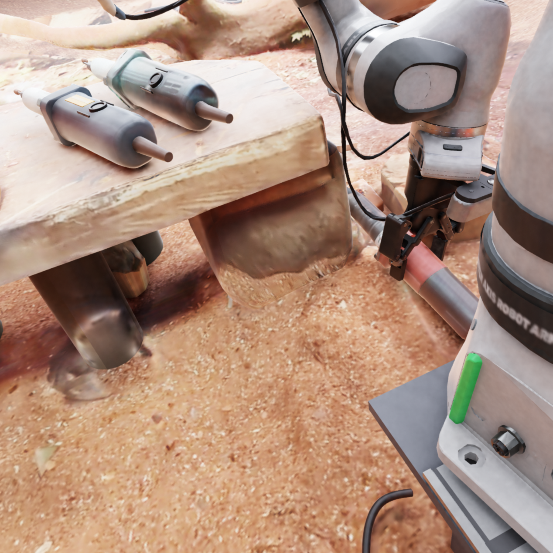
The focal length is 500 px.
What's the distance from my viewpoint to the surface at <59, 289>?
About 26.3 inches from the camera.
How far from the camera would you say the surface at <470, 206> is?
22.1 inches, roughly.
what depth is the surface at <330, 206> at
About 27.6 inches from the camera.
what is distance of the surface at <514, 456> to the camera
11.7 inches.
How far away from the viewer does the surface at <482, 66> sit?
Approximately 21.0 inches.
Depth reading at the surface at <424, 85>?
About 20.3 inches from the camera.
Depth to the surface at <197, 89>, please.
23.1 inches, roughly.
